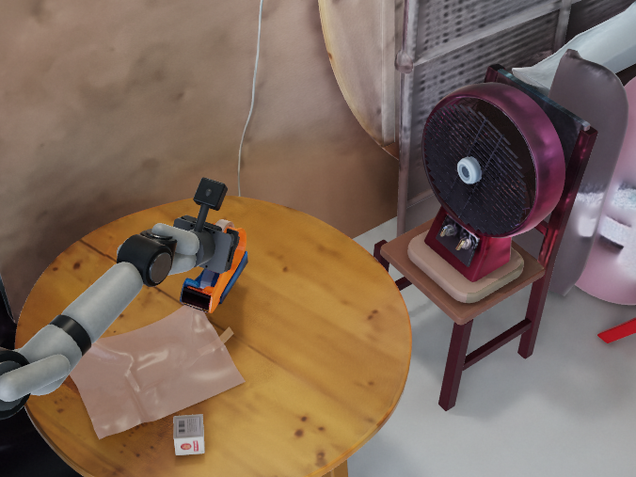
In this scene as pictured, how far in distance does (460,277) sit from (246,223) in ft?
1.607

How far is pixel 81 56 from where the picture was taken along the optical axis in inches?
72.81

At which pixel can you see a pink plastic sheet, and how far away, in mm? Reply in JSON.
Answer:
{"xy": [177, 347], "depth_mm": 1648}

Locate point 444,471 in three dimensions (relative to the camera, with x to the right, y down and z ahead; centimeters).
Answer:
(27.0, 49.9, 215.4)

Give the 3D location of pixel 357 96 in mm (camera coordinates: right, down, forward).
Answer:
(91, -331, 2297)

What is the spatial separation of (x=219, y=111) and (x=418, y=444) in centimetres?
84.9

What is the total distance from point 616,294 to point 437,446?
2.064ft

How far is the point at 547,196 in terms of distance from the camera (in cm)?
186.3

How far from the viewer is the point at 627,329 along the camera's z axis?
2365mm

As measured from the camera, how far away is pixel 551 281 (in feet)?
8.124

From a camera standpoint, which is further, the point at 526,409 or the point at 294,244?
the point at 526,409

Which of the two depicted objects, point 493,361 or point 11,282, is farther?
point 493,361

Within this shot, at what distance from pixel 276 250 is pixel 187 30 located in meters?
0.499

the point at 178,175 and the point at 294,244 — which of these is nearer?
the point at 294,244

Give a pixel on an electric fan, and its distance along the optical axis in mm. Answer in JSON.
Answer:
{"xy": [502, 140], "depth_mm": 1919}

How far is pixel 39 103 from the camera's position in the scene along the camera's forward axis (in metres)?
1.846

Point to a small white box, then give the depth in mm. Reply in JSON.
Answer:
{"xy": [189, 431], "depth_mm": 1492}

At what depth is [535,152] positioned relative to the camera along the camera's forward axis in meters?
1.825

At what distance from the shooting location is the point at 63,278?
1759 millimetres

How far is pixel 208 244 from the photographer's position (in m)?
1.540
